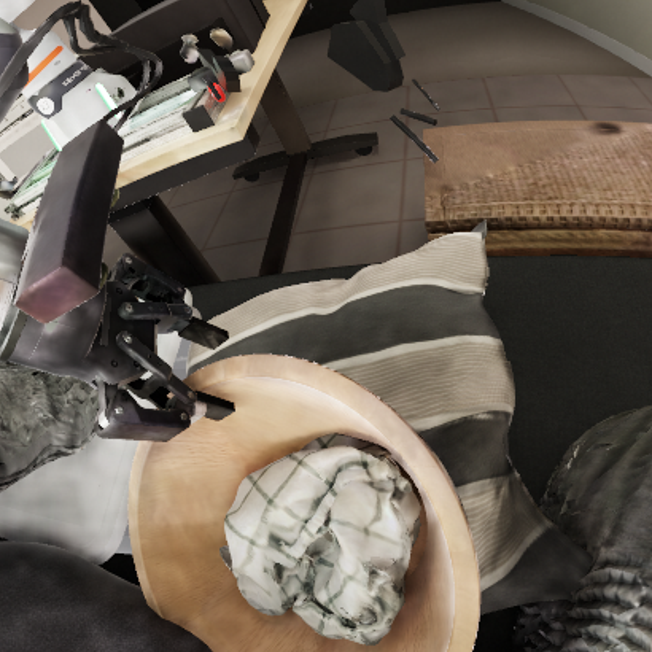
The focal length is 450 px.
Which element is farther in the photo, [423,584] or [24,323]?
[423,584]

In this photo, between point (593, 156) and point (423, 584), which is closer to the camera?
point (423, 584)

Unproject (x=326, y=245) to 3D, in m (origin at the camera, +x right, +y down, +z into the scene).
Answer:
(0.007, -0.276, 1.551)

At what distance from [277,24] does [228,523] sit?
3.776 feet

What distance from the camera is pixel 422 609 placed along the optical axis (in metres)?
0.30

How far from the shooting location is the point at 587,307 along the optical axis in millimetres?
583

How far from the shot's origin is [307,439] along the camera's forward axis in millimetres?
406

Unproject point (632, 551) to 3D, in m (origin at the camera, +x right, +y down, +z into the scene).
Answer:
(0.188, 0.118, 0.204)

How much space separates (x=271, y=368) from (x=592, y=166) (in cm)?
87.9

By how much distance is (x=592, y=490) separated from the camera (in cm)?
28.4

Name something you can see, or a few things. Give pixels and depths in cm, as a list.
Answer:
- checked cloth [304, 533]: 33.6 cm

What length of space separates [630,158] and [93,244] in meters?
1.04

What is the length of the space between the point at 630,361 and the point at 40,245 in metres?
0.63

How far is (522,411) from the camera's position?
522mm

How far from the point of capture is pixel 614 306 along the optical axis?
1.871 feet

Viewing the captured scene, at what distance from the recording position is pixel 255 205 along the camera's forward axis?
6.159 feet

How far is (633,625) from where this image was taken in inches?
6.60

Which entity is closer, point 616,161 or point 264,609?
point 264,609
